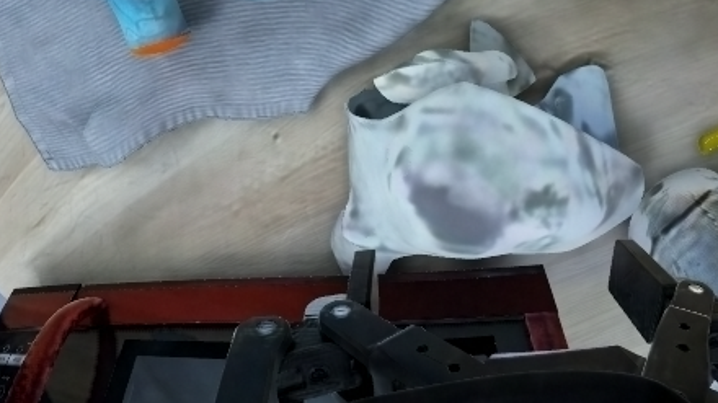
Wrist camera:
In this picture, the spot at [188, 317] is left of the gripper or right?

left

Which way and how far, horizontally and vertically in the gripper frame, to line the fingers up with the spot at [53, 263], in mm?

left 365 mm / down 80 mm

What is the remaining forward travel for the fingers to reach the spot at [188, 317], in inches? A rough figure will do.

4 in

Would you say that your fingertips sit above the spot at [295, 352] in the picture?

yes

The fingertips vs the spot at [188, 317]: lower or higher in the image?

higher

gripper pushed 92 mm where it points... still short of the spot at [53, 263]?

yes

